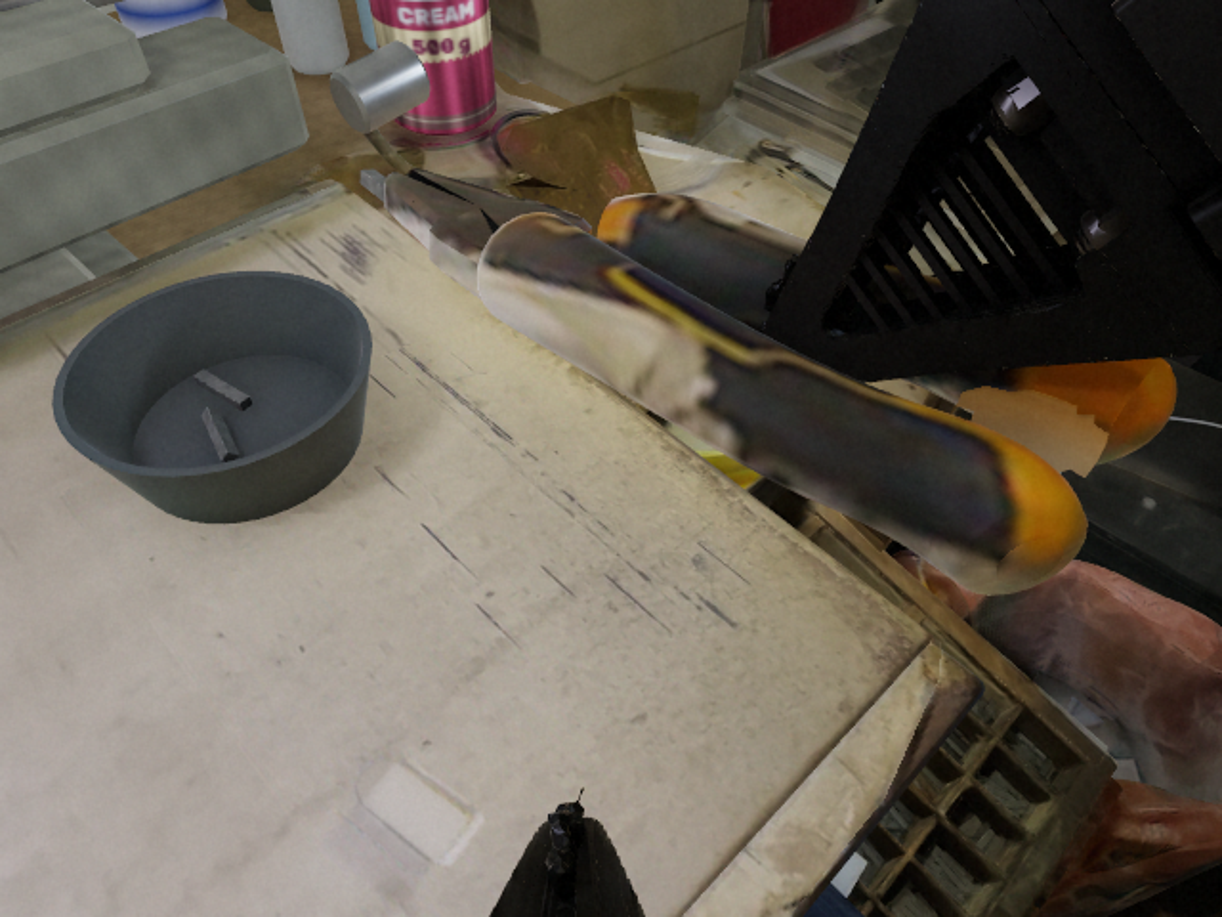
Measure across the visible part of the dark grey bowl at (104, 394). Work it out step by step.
Real span ≈ 8.8 cm
Edges: (53, 397), (366, 397)
Apparent span = 366 - 53 = 313 px
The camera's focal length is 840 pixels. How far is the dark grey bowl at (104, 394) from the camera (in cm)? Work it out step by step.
Depth = focal length × real span / apparent span = 840 × 8.8 / 313 = 23.6 cm
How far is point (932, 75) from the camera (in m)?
0.12
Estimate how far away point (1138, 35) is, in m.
0.09
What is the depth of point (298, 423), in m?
0.27
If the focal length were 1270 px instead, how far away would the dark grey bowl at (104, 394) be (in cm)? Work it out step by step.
Depth = focal length × real span / apparent span = 1270 × 8.8 / 313 = 35.7 cm
